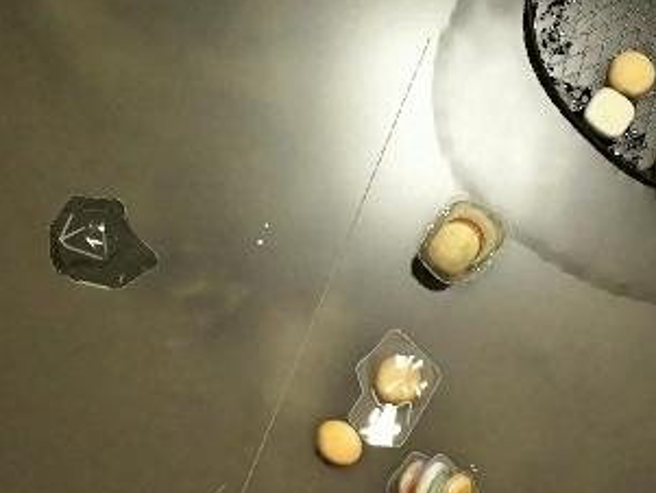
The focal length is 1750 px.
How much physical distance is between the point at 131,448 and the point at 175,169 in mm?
138

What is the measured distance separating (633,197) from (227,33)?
0.723 feet

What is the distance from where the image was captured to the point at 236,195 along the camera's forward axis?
0.860 m

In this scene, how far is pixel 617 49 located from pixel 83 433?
331 millimetres

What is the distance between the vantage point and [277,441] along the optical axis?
84.9 centimetres

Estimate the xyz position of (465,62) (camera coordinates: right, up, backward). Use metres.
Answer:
(0.069, 0.093, -0.882)

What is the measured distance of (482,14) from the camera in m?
0.886

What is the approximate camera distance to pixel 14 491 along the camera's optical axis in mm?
831

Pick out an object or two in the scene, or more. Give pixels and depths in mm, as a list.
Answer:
- clear plastic package (397, 395): 845 mm
- clear plastic packaging (83, 236): 830 mm
- cream rounded block (613, 121): 875 mm

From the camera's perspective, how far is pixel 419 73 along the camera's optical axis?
87.9 centimetres

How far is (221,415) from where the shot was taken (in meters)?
0.847

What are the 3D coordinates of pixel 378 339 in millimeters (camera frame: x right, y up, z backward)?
(25, -46, -861)

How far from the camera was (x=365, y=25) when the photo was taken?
878 millimetres

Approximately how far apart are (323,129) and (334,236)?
0.054 m

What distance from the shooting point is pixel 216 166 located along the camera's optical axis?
86.1 centimetres
